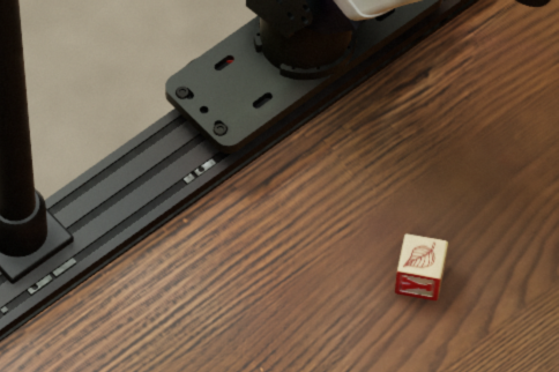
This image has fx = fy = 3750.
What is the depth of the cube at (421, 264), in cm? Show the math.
True size ≈ 4.1 cm
Opposite edges: (415, 296), (427, 236)
Size in the image = √((427 - 415)² + (296 - 236)²) = 61 px
Distance = focal length × true size / size in the image = 3750 × 4.1 / 61 = 252.0 cm
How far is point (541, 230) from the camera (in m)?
2.539
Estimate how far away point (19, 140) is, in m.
2.408
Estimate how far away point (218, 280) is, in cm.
253.2
